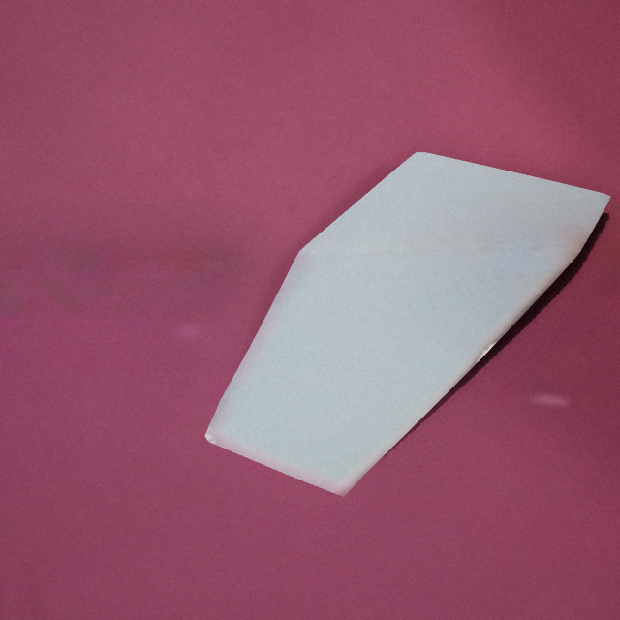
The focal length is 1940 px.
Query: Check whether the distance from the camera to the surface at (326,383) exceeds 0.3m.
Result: Yes.
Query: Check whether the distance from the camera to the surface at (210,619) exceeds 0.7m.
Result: No.
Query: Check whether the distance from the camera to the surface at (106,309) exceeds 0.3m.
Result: Yes.
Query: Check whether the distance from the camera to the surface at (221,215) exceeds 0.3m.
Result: Yes.
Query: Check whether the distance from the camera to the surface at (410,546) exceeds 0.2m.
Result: Yes.
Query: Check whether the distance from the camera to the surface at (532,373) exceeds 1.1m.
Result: No.
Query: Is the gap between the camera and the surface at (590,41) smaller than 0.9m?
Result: Yes.
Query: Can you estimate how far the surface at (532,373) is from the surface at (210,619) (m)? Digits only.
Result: 0.11
